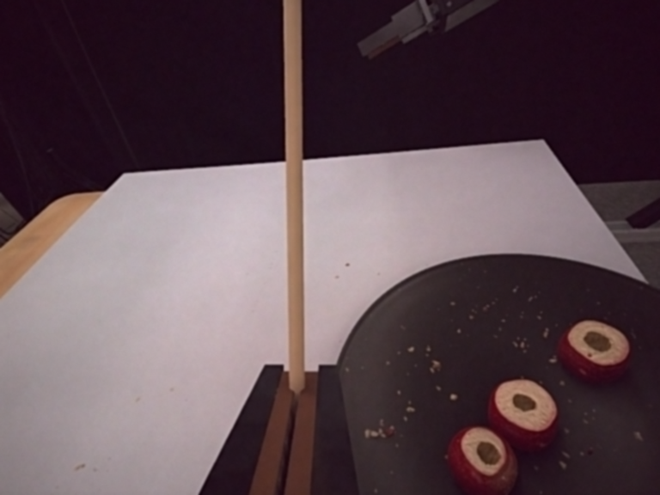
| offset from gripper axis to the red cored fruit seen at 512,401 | right: 9 cm, down: 5 cm |
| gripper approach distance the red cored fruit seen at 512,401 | 10 cm |
